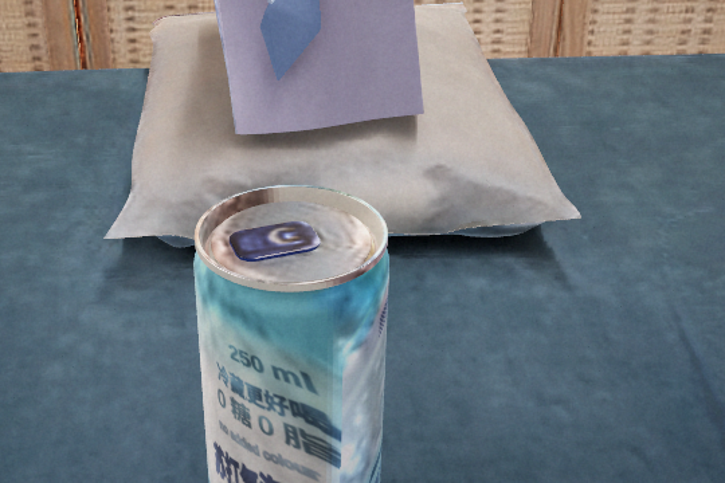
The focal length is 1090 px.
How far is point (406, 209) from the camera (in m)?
0.56
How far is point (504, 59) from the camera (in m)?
0.79
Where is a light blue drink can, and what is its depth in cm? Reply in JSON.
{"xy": [302, 380], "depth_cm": 29.4}
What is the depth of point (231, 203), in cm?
31.6
